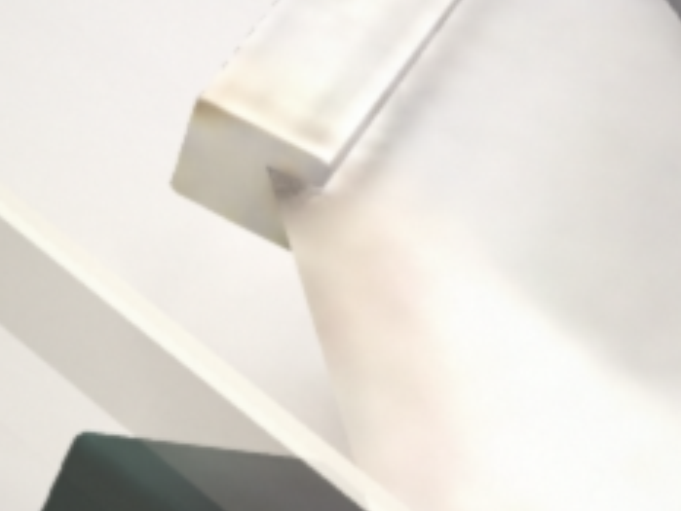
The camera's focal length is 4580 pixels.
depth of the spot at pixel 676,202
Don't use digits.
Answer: twenty-one inches
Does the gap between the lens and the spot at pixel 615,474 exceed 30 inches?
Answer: nope
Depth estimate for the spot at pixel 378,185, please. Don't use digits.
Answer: twenty-one inches
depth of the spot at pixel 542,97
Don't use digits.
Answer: twenty-two inches
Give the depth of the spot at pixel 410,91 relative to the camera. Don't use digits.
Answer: twenty-two inches
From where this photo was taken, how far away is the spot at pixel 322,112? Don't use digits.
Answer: twenty-one inches
